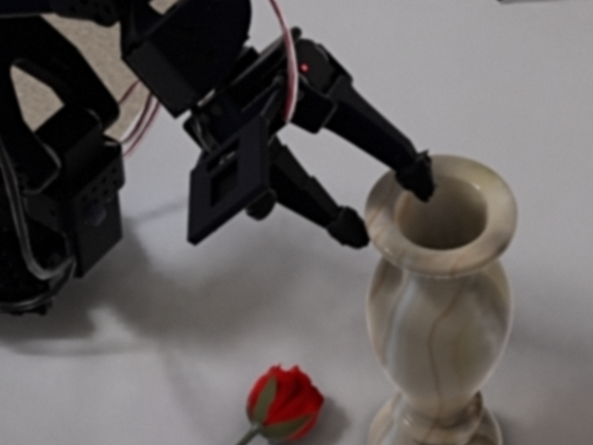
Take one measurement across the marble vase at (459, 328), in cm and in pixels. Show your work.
Actual size ≈ 7.0 cm
Edges: (368, 328), (510, 328)
Size in pixels = 510 - 368 = 142 px
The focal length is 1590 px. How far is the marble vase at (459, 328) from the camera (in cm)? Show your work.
Depth = focal length · actual size / size in pixels = 1590 · 7.0 / 142 = 78.4 cm
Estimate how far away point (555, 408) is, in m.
0.91
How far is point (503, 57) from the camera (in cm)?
112.7
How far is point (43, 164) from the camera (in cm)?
83.5
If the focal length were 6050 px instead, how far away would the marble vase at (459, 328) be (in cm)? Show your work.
Depth = focal length · actual size / size in pixels = 6050 · 7.0 / 142 = 298.2 cm
